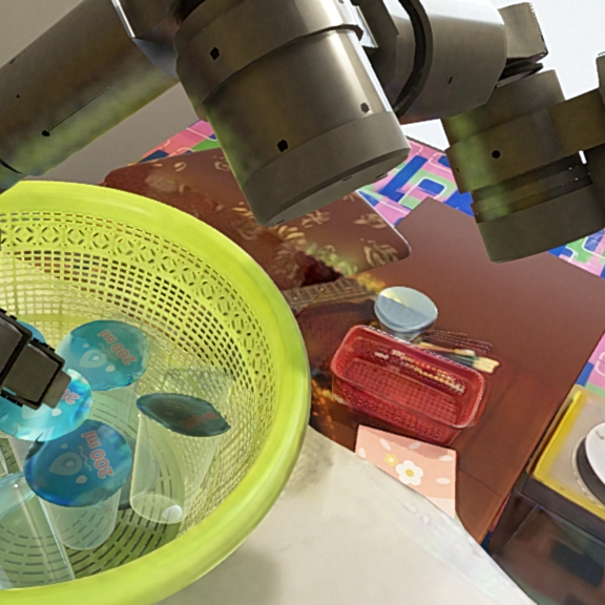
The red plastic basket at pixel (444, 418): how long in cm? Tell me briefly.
Roughly 22.9 cm.
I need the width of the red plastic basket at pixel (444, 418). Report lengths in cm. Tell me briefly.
roughly 14.0 cm
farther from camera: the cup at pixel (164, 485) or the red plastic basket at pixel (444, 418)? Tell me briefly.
Looks like the red plastic basket.
